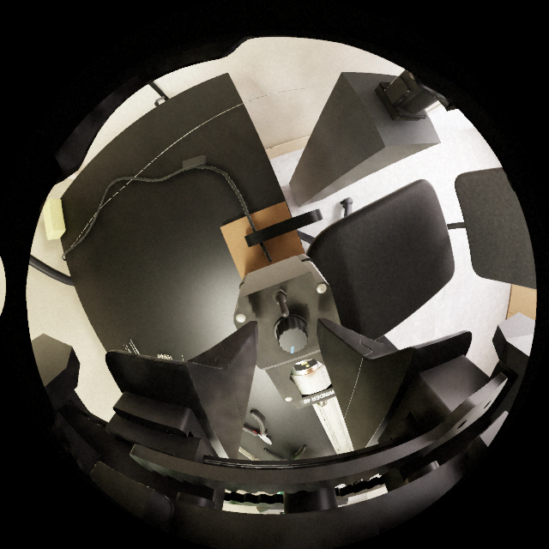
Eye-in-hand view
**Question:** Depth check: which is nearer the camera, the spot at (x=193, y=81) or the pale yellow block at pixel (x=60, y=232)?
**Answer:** pale yellow block at pixel (x=60, y=232)

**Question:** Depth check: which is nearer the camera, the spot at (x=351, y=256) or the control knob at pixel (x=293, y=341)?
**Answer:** control knob at pixel (x=293, y=341)

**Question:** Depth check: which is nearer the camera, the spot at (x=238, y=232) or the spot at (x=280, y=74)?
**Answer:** spot at (x=238, y=232)

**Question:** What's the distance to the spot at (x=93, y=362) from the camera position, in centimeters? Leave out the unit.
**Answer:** 23.0

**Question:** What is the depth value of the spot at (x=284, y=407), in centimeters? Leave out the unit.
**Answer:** 27.4

